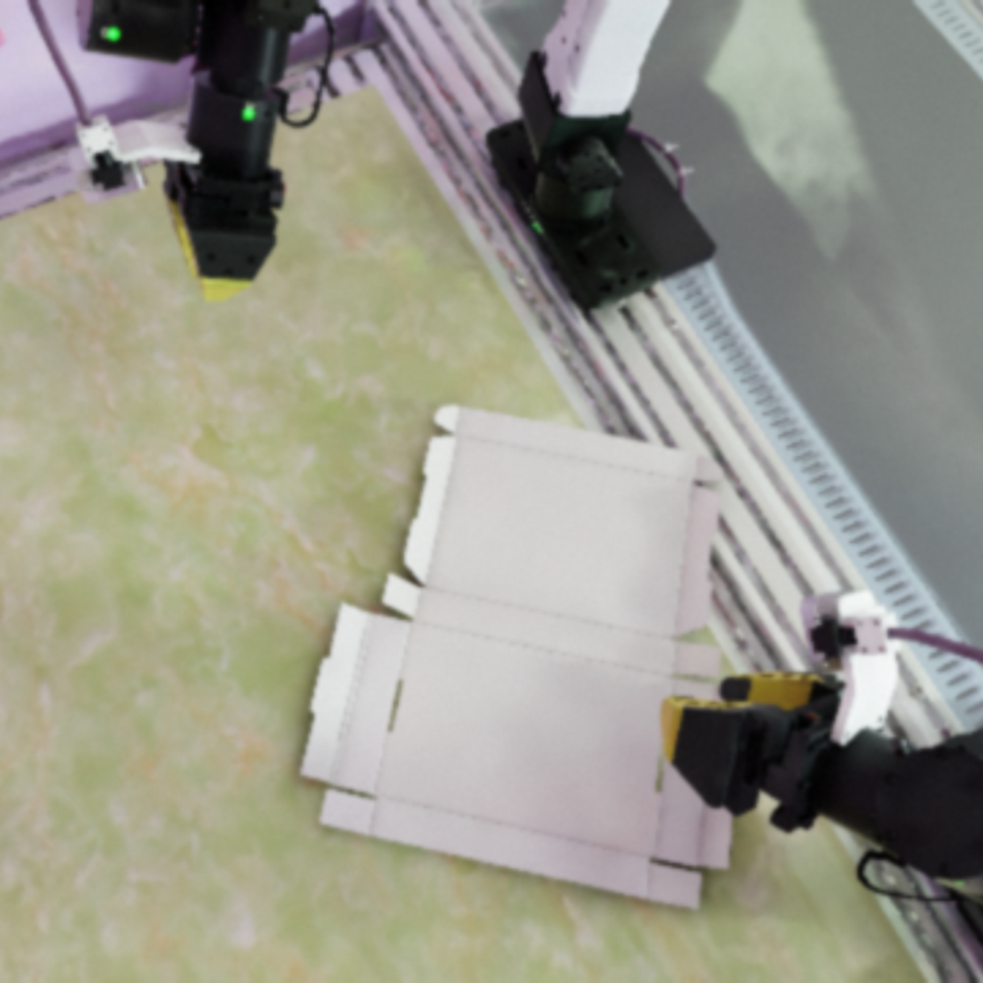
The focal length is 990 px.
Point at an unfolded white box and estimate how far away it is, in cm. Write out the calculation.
Position in the image: (582, 623)
Edges: (502, 865), (595, 431)
Apparent span = √((595 - 502)² + (865 - 431)²) = 444 px
Physical span ≈ 33.8 cm
Depth = focal length × physical span / apparent span = 990 × 33.8 / 444 = 75.4 cm
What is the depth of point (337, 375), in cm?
82.5
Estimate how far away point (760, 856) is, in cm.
68.8
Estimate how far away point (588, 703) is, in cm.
72.3
